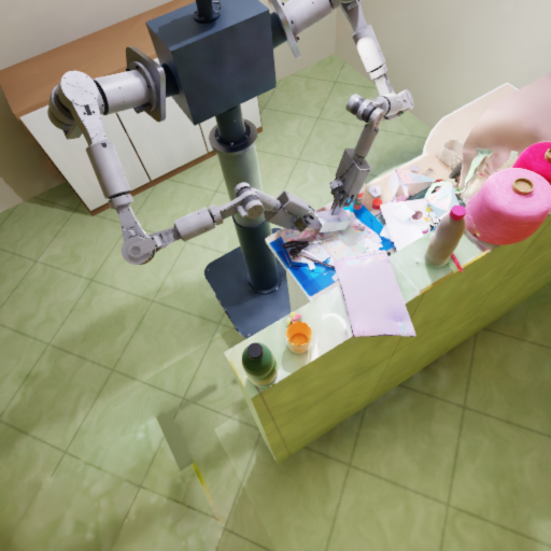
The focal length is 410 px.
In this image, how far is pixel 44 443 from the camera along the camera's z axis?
6.876 ft

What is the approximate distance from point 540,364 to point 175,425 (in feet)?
6.225

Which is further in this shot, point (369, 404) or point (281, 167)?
point (281, 167)

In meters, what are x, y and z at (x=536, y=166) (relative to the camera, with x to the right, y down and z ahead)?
(0.608, -0.255, 0.945)

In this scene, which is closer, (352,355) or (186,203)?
(352,355)

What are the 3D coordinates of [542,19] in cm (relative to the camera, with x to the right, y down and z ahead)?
(128.7, -123.0, 195.1)

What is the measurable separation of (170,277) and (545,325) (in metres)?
2.147

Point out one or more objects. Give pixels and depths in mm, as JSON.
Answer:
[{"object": "blue mat", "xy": [311, 286], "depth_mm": 1238}, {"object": "pink yarn cone", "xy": [516, 217], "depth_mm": 895}, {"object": "green bottle", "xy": [255, 369], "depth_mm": 781}]

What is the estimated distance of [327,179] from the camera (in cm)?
281.6

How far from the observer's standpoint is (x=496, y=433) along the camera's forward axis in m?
1.938

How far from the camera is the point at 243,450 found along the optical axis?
1997 millimetres

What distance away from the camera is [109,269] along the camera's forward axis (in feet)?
8.529

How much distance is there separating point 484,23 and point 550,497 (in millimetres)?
2395

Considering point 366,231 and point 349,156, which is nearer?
point 349,156

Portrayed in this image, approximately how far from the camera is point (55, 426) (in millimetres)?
2135

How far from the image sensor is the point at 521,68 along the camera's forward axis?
2162 mm

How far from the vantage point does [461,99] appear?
8.544ft

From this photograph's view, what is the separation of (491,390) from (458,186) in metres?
1.206
